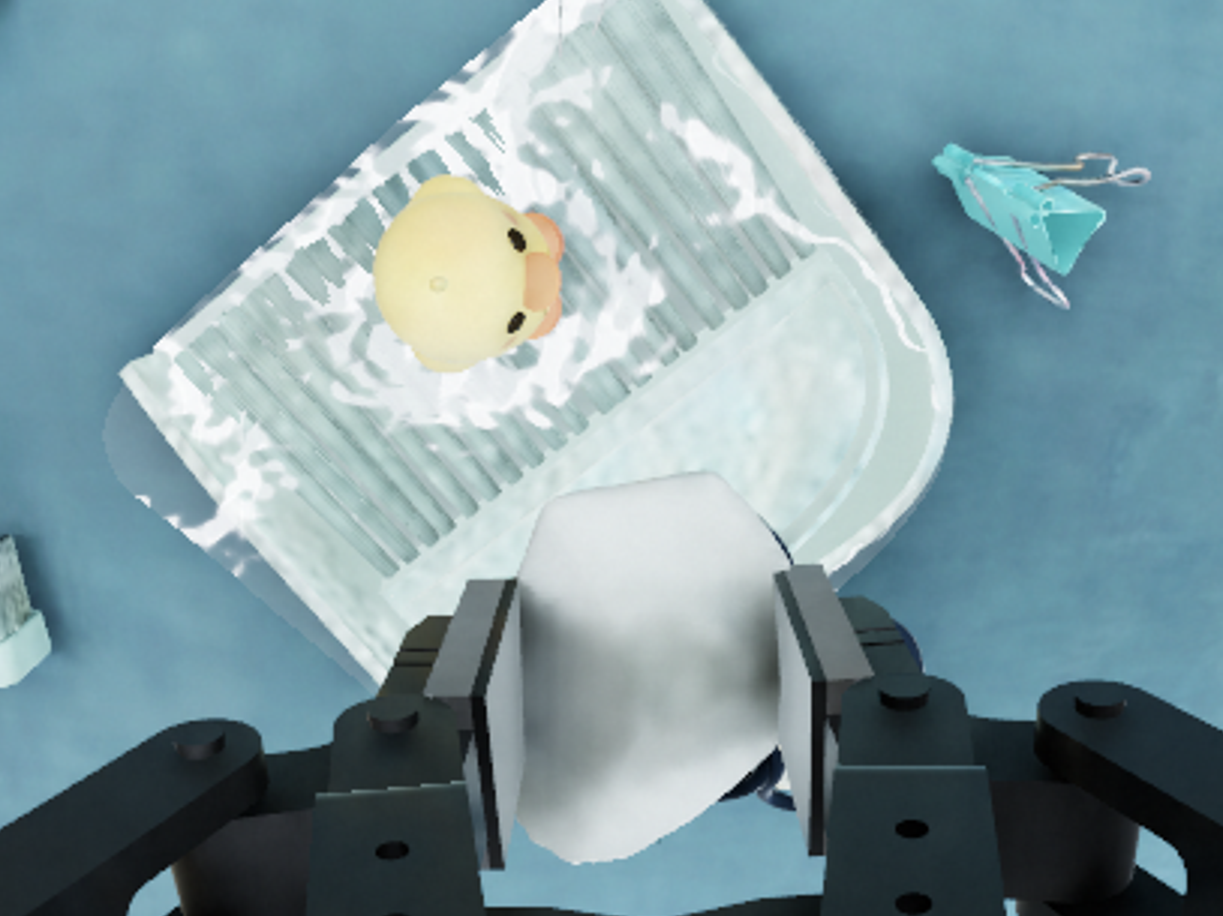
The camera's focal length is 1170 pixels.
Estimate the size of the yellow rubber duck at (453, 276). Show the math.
Physical size ≈ 3.8 cm
Endpoints: (379, 240), (555, 325)
Apparent size = √((555 - 379)² + (325 - 240)²) = 195 px
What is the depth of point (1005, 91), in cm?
24.4
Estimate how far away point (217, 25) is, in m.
0.234
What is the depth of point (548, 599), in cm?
14.4
